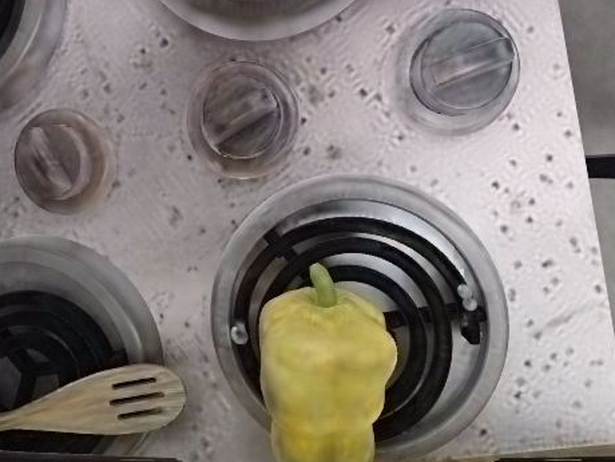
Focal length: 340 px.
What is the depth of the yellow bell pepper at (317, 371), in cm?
10.6
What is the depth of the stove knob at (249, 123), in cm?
15.1
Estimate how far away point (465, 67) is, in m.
0.129
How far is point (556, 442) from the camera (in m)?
0.155
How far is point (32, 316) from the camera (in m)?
0.164
